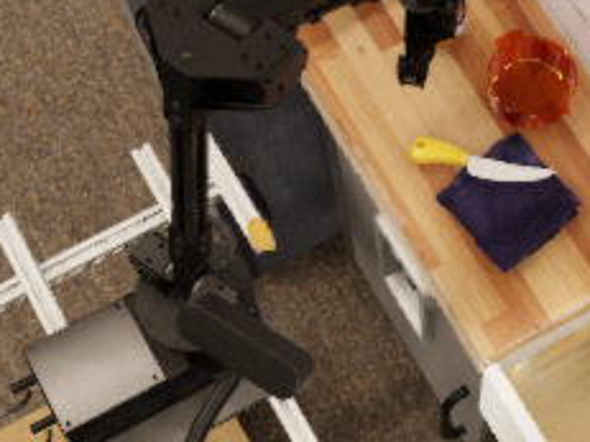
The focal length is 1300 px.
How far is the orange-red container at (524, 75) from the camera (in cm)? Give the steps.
Physical size ~ 9.1 cm
Edges: (517, 127), (543, 38)
Apparent size = sqrt((543 - 517)**2 + (127 - 38)**2) = 93 px
Distance = focal length * physical size / apparent size = 1300 * 9.1 / 93 = 127.2 cm
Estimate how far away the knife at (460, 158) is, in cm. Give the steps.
Physical size ~ 13.0 cm
Edges: (411, 147), (545, 178)
Apparent size = sqrt((545 - 411)**2 + (178 - 147)**2) = 138 px
Distance = focal length * physical size / apparent size = 1300 * 13.0 / 138 = 122.5 cm
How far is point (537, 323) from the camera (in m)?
1.19
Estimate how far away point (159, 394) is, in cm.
110.4
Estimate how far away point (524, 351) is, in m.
1.22
